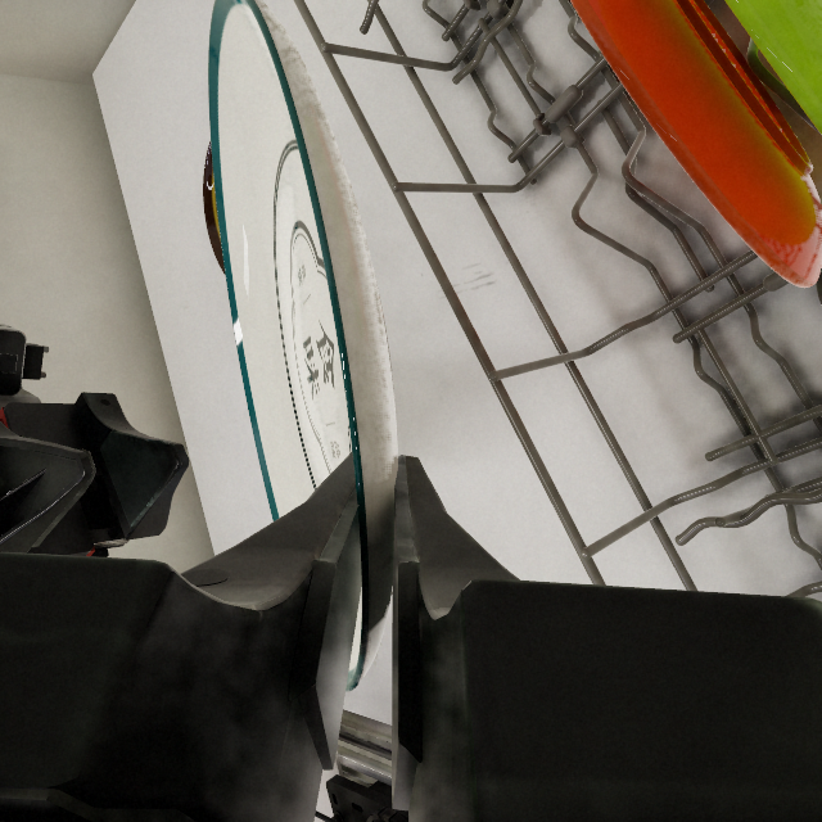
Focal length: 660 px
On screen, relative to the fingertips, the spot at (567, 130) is higher.
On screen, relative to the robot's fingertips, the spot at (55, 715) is lower.
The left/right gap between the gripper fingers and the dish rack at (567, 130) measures 7.3 cm right.
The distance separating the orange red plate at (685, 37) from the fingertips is 13.2 cm.
